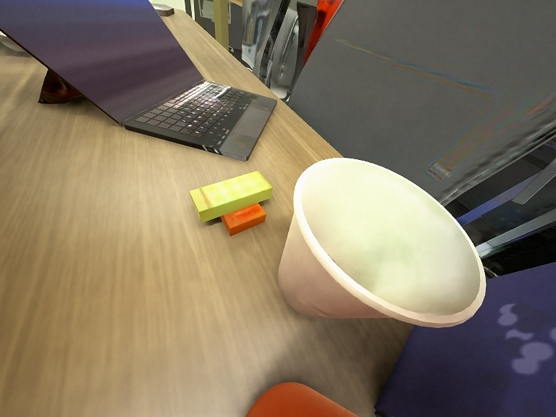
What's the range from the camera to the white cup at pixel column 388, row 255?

12.7 cm

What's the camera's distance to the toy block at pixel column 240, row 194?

17.5 cm

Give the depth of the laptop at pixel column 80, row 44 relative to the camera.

22.8 cm

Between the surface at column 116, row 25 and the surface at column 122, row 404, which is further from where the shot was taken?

The surface at column 116, row 25

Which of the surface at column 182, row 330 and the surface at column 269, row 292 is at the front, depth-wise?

The surface at column 182, row 330

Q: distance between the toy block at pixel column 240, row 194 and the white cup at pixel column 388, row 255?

14.2 cm

